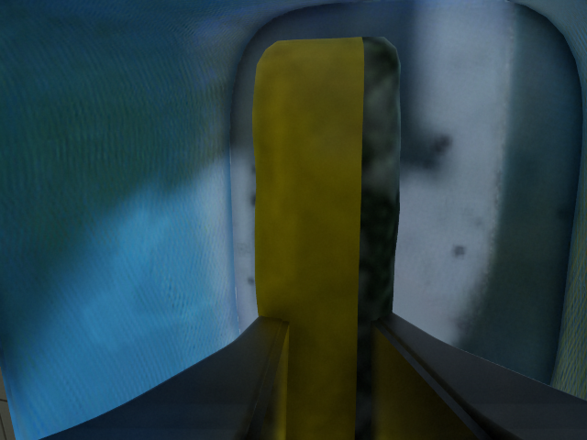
What's the range from the camera to the yellow sponge at 335,225? Measure in centimeters. No need to be exact.

8

What's the depth to the spot at pixel 426,403? Measure in centimeters. No need to be exact.

6

What is the depth value of the spot at pixel 412,82? Measure in centimeters. No need to be exact.

15

